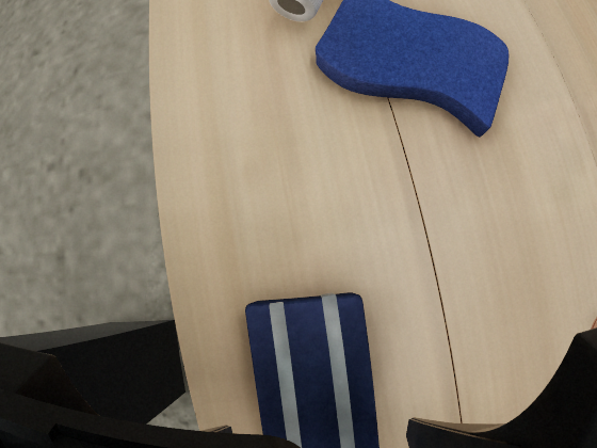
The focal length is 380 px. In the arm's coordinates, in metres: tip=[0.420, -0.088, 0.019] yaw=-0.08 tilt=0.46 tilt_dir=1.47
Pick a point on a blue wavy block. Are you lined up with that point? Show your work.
Blue wavy block: at (407, 47)
Where the gripper would land: (319, 410)
Gap right in the image ≈ 0.066 m
Gap up in the image ≈ 0.201 m
Image right, in the arm's axes = (cos(yaw), sin(yaw)) = (cos(-0.08), sin(-0.08)) = (0.997, -0.080)
Image up, in the arm's axes = (-sin(yaw), cos(yaw)) = (0.080, 0.997)
Move = gap right · image right + gap up · image up = 0.066 · (0.997, -0.080) + 0.201 · (0.080, 0.997) = (0.082, 0.195) m
Goal = tip + move = (0.420, -0.088) + (0.082, 0.195) = (0.502, 0.107) m
Length of the move = √(0.082² + 0.195²) = 0.212 m
Lined up (within 0.02 m)? 0.212 ≥ 0.02, so no
